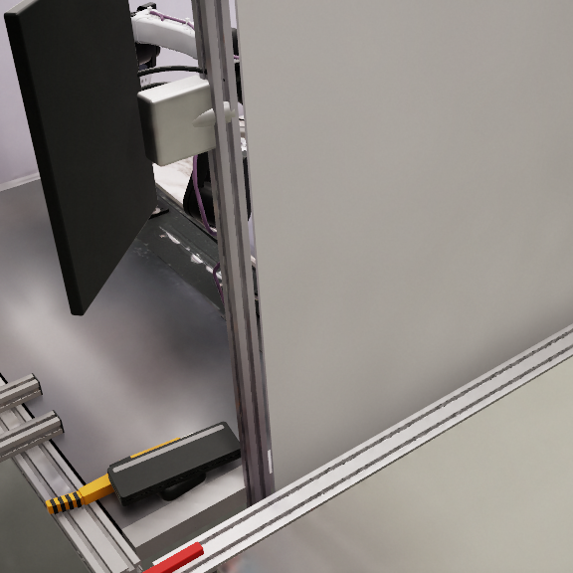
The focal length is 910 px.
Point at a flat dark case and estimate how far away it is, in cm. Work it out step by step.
Position in the image: (161, 477)
Edges: (113, 488), (235, 436)
Apparent span = sqrt((235 - 113)^2 + (488 - 436)^2) = 133 px
True span ≈ 19.7 cm
Distance from the camera = focal length * true span / apparent span = 910 * 19.7 / 133 = 134.8 cm
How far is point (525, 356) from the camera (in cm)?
161.1
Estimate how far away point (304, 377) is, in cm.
131.7
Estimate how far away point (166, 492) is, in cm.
134.1
